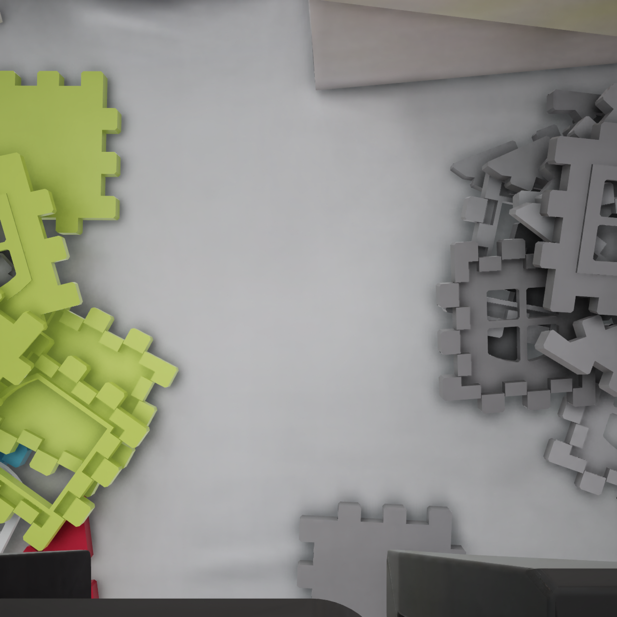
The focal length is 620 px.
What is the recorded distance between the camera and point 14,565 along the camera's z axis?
91 millimetres

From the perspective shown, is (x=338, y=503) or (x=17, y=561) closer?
(x=17, y=561)

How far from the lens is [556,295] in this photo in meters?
0.177

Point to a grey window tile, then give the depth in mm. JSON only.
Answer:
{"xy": [584, 204], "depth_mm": 173}

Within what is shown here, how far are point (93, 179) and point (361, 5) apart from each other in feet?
0.331

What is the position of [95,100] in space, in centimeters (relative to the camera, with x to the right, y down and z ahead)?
(-6.9, -6.8, 20.3)

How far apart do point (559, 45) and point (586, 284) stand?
74mm

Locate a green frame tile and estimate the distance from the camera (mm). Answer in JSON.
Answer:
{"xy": [116, 433], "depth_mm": 195}

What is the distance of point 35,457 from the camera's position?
7.71 inches

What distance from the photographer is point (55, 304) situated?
7.44 inches

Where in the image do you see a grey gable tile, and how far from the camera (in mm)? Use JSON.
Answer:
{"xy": [526, 166], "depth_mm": 186}

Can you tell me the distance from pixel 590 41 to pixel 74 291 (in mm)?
174

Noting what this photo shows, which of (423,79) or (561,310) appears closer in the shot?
(561,310)

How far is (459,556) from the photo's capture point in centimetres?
8.3

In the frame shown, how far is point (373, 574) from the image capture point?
0.198 meters

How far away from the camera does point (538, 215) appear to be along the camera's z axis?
0.177 metres

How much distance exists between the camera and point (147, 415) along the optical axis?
0.651 feet

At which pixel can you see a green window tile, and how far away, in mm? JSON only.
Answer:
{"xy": [19, 202], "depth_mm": 186}

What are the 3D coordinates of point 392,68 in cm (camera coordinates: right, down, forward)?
(2.6, -7.5, 19.5)

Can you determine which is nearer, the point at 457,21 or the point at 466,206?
the point at 457,21

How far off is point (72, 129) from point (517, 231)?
0.146 meters
